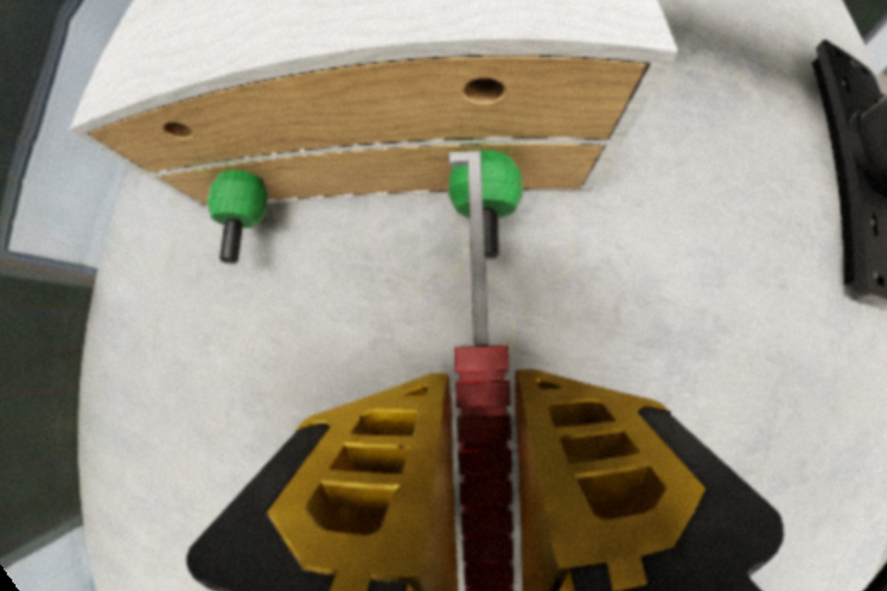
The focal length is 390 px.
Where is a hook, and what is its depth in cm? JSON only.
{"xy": [486, 531], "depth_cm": 7.4}
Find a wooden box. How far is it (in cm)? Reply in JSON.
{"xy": [336, 47], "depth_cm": 8.6}
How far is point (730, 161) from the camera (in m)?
0.183
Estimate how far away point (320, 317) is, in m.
0.170
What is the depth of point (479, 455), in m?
0.079
